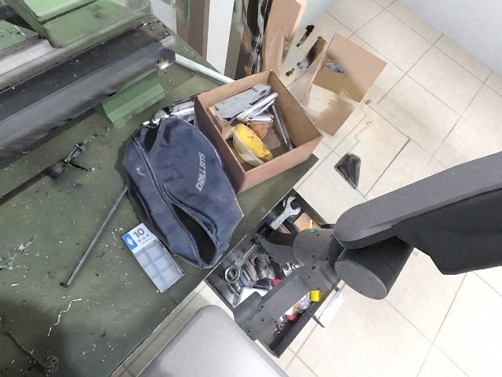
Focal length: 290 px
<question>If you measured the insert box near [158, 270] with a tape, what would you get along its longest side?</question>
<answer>around 9.7 cm</answer>
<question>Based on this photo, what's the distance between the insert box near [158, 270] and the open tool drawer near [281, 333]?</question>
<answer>around 28.9 cm</answer>
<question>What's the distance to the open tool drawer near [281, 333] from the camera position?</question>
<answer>around 55.0 cm</answer>
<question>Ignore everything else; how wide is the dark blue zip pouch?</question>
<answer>around 14.1 cm</answer>
